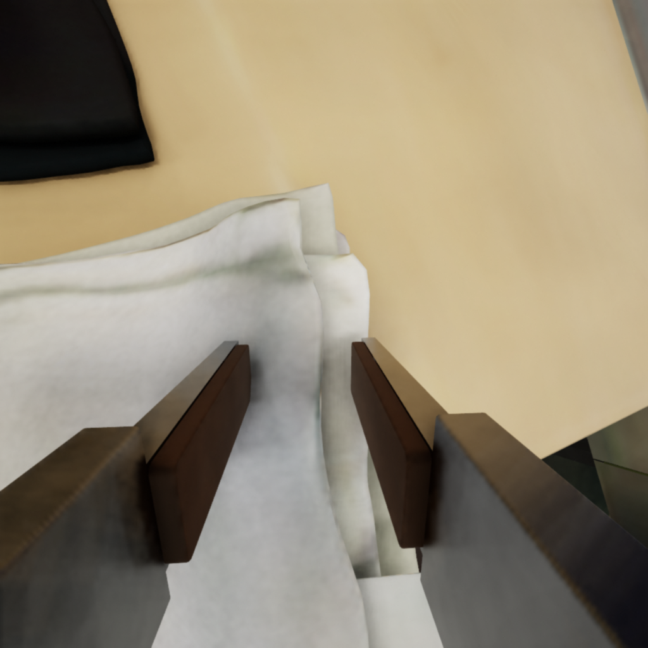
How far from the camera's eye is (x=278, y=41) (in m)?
0.225

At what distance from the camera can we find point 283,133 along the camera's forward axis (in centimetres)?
21.8

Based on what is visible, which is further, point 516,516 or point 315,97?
point 315,97

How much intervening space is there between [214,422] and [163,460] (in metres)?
0.014

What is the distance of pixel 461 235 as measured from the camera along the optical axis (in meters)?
0.251

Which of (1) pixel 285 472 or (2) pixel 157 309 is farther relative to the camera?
(2) pixel 157 309

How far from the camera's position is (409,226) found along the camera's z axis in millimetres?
238

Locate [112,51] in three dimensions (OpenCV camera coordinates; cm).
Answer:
(-11.9, -15.4, 16.6)

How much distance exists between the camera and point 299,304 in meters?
0.082

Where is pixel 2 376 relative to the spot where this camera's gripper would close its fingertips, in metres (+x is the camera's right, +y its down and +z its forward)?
(-0.095, 0.004, 0.011)

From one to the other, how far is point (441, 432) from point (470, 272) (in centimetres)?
24.9

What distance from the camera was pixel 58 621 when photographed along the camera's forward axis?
22 millimetres

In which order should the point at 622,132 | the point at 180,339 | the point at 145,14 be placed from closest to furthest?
the point at 180,339 < the point at 145,14 < the point at 622,132

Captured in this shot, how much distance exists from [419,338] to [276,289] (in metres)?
0.170

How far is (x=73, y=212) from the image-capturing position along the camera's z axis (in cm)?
17.6

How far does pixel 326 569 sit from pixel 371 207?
0.727 feet

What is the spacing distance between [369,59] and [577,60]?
25.3 cm

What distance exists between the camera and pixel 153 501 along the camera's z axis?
0.035 meters

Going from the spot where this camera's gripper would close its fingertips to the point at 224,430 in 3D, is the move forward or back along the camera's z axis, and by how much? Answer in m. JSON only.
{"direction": "back", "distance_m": 0.027}

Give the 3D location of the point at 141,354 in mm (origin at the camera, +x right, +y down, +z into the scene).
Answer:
(-60, 10, 97)

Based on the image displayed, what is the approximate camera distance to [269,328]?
3.30 inches

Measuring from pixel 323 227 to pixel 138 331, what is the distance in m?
0.076

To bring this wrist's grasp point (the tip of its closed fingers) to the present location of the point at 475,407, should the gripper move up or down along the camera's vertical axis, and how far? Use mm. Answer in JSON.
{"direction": "down", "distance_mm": 55}

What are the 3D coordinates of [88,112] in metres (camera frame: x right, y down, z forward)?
(-0.122, -0.110, 0.153)

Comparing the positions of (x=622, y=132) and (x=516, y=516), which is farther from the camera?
(x=622, y=132)

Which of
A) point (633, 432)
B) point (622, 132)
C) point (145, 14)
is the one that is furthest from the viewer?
point (633, 432)

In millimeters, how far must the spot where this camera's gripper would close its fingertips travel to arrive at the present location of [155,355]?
50
